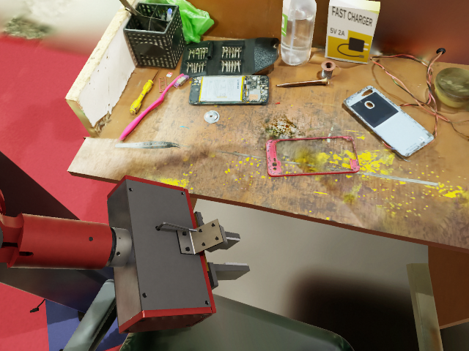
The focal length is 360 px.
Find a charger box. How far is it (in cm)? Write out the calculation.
Position in the image: (354, 37)
Endpoints: (327, 26), (374, 32)
Apparent size = √((374 − 327)² + (32 − 26)²) = 47 px
Physical size ≈ 8.4 cm
Distance from the camera = focal length × physical size / apparent size = 360 × 8.4 / 47 = 64.3 cm
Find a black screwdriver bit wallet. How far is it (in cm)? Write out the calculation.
Position in the image: (220, 54)
Endpoints: (181, 60), (279, 55)
Apparent size = √((279 − 181)² + (60 − 55)²) = 98 px
Physical size ≈ 20.8 cm
Distance from the camera = focal length × physical size / apparent size = 360 × 20.8 / 98 = 76.4 cm
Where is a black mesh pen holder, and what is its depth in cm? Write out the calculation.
Position in the image: (166, 50)
Endpoints: (153, 67), (157, 3)
Apparent size = √((157 − 153)² + (67 − 3)²) = 64 px
Physical size ≈ 12.6 cm
Distance from the camera = focal length × physical size / apparent size = 360 × 12.6 / 64 = 70.9 cm
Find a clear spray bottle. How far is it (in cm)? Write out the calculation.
Position in the image: (292, 44)
Endpoints: (281, 31), (312, 33)
Apparent size = √((312 − 281)² + (33 − 31)²) = 31 px
Physical size ≈ 5.9 cm
Distance from the camera = focal length × physical size / apparent size = 360 × 5.9 / 31 = 68.5 cm
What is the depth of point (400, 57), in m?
0.726
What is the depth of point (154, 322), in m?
0.325
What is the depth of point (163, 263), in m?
0.347
